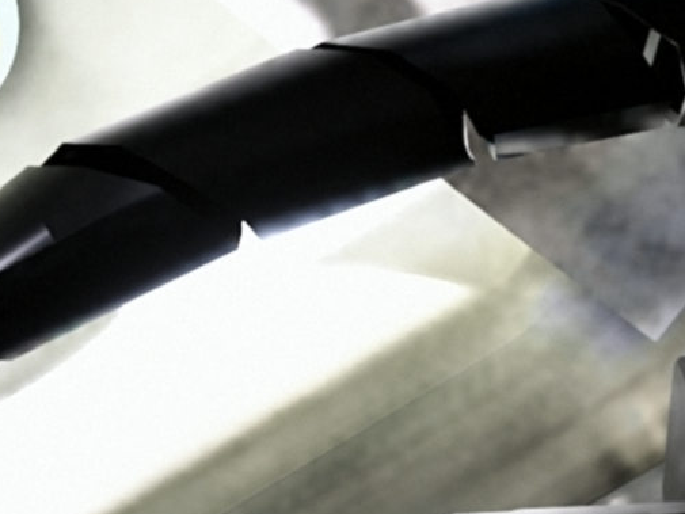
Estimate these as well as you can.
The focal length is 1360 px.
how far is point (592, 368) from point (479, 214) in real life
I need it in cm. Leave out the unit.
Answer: 4.9
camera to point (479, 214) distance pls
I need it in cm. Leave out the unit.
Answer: 26.4
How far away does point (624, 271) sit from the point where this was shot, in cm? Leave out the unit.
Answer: 21.2
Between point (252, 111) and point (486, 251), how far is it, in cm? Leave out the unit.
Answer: 18.3
